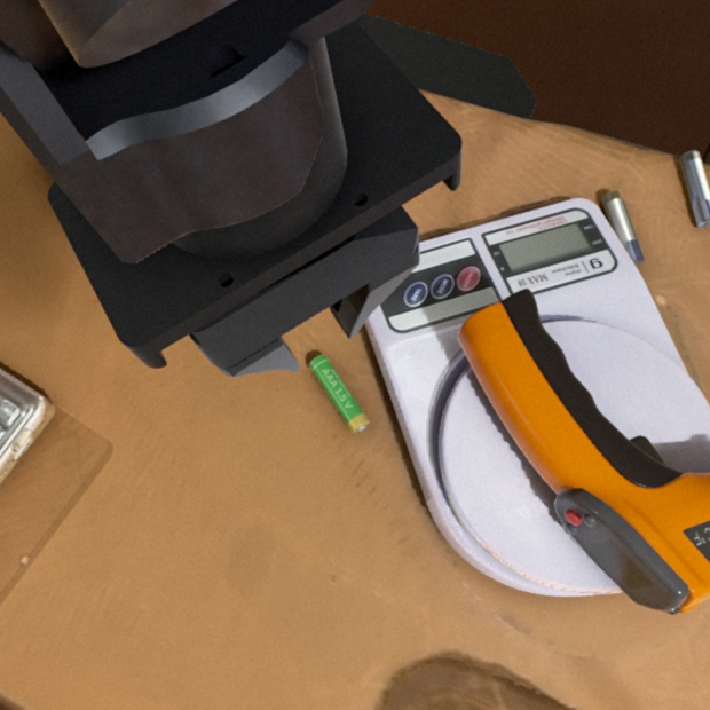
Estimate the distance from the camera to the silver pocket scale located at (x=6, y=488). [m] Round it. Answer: about 0.29 m
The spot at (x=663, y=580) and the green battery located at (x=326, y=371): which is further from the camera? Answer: the green battery located at (x=326, y=371)
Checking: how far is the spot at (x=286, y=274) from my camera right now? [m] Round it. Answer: about 0.16 m
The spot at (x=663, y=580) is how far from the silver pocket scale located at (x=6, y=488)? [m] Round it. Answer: about 0.29 m
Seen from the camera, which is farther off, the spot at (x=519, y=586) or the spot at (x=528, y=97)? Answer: the spot at (x=528, y=97)
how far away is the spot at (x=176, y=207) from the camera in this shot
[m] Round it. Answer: about 0.13 m
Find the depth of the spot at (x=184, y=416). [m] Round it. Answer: about 0.32 m
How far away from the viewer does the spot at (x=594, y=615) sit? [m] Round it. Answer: about 0.29 m
